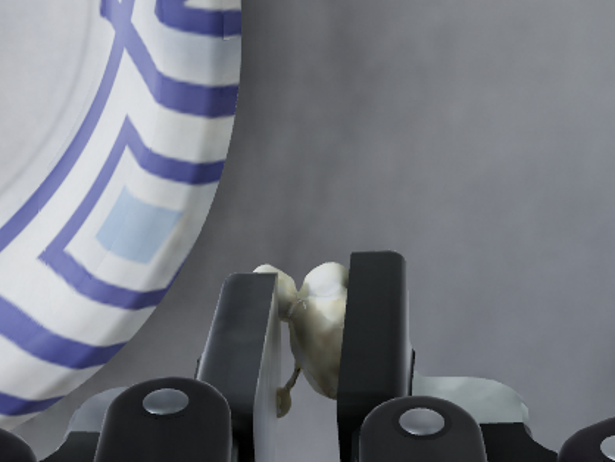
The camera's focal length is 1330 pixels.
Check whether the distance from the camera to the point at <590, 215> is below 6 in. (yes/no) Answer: No
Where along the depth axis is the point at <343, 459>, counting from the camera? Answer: 5.3 in
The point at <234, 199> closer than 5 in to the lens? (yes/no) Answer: No
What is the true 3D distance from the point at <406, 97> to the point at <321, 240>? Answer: 1.2 in
